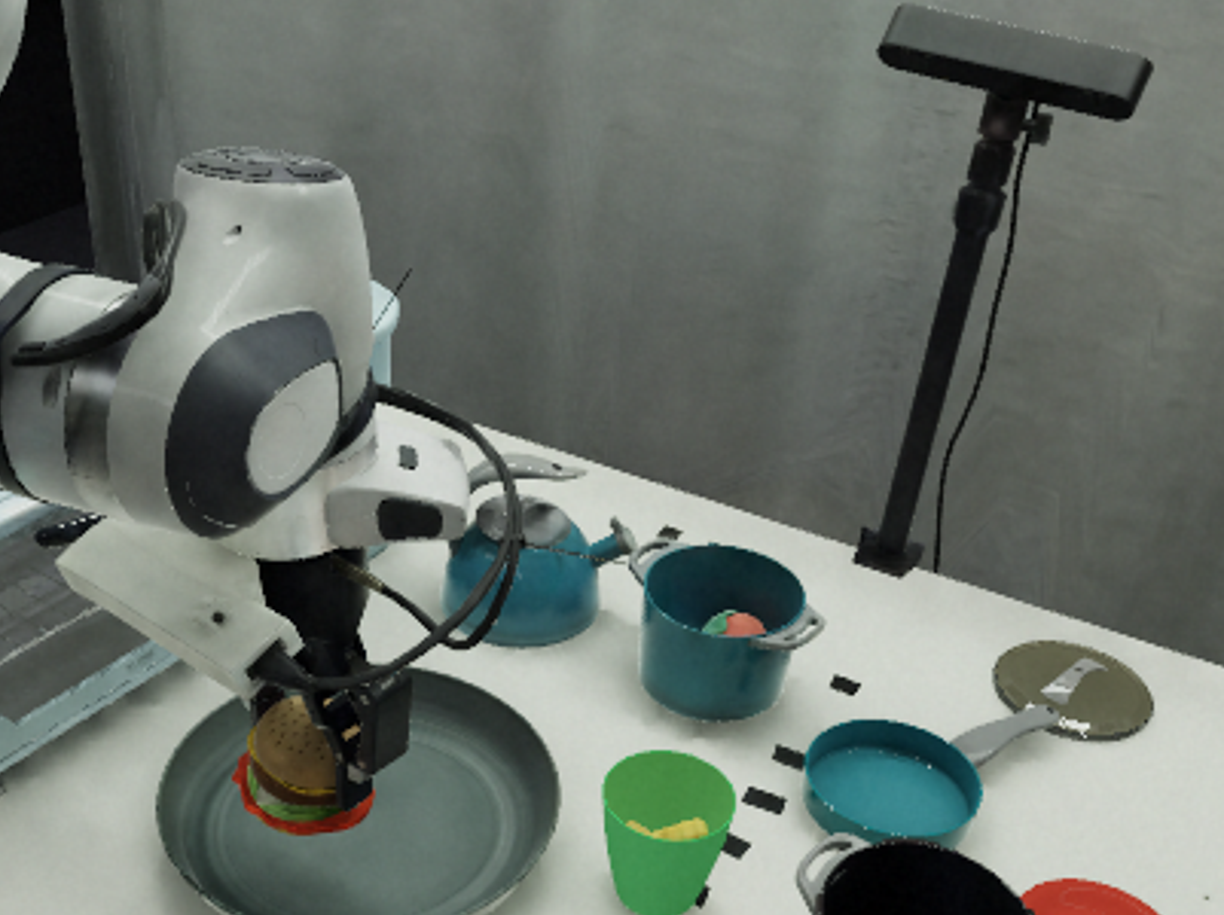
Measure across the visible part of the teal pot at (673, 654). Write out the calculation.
Actual size ≈ 12.4 cm
Edge pixels: (640, 629), (823, 629)
Size in the image = 823 - 640 = 183 px
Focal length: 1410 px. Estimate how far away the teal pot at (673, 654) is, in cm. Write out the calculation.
Depth = focal length × actual size / size in the image = 1410 × 12.4 / 183 = 95.5 cm
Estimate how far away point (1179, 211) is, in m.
1.31
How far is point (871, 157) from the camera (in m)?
1.45
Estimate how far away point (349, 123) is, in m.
1.71
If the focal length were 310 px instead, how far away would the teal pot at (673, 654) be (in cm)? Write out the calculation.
Depth = focal length × actual size / size in the image = 310 × 12.4 / 183 = 21.0 cm
